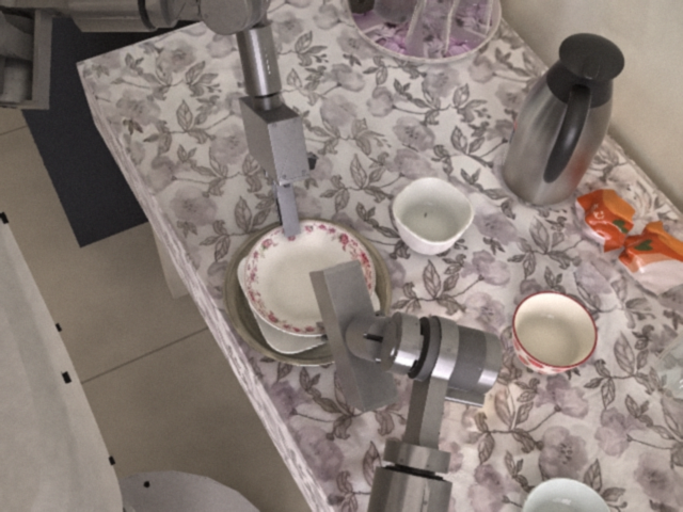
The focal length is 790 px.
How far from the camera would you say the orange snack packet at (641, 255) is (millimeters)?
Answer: Roughly 1171 millimeters.
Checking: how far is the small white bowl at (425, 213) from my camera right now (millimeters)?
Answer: Roughly 1216 millimeters.
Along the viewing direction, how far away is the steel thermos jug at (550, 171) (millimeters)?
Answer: Roughly 1089 millimeters.
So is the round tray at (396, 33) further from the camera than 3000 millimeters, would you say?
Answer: No.
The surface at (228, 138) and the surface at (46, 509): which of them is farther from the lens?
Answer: The surface at (228, 138).
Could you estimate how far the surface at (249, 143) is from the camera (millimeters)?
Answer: Roughly 1126 millimeters.
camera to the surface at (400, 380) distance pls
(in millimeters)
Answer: Roughly 1080 millimeters.
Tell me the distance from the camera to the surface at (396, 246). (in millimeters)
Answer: Roughly 1191 millimeters.
